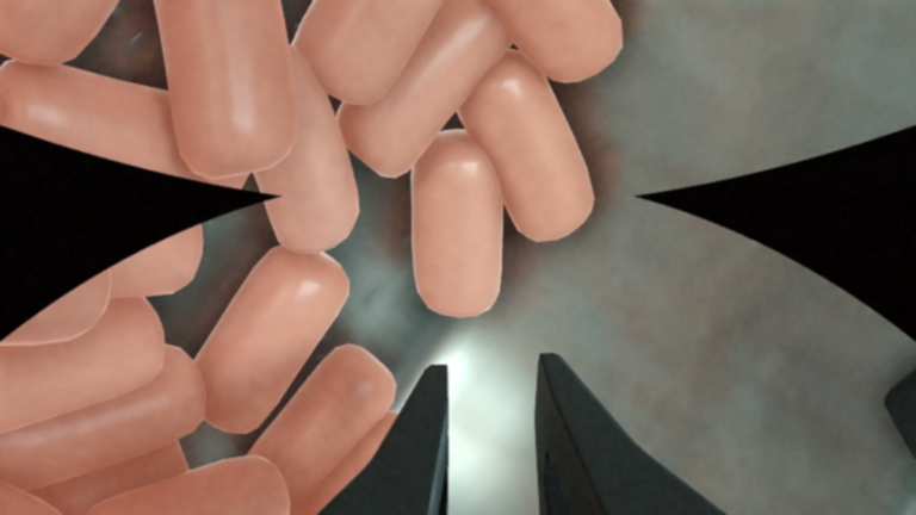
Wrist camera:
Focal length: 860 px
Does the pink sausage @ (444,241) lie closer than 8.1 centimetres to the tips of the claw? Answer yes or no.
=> Yes.
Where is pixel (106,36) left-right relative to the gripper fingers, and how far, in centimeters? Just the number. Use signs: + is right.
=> -6.1
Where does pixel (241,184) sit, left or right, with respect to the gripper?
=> left
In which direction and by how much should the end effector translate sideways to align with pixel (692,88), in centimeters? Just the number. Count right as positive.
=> +3.9
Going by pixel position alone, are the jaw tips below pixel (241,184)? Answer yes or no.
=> Yes.
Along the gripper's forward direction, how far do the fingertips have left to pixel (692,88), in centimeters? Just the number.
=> 5.4
